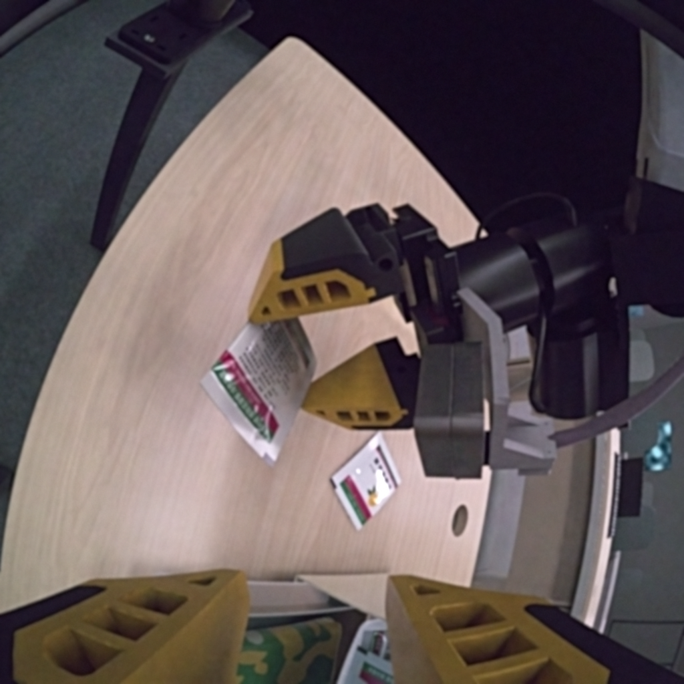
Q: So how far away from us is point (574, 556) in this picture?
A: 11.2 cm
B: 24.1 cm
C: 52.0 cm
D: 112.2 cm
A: D: 112.2 cm
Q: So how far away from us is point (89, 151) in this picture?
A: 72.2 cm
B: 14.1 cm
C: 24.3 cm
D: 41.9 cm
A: A: 72.2 cm
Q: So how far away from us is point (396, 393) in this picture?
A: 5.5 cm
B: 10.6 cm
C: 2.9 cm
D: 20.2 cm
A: D: 20.2 cm
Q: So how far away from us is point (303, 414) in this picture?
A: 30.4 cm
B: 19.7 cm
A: A: 30.4 cm
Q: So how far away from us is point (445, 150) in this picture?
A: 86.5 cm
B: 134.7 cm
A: B: 134.7 cm
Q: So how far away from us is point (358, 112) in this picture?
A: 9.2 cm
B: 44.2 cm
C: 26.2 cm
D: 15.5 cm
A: B: 44.2 cm
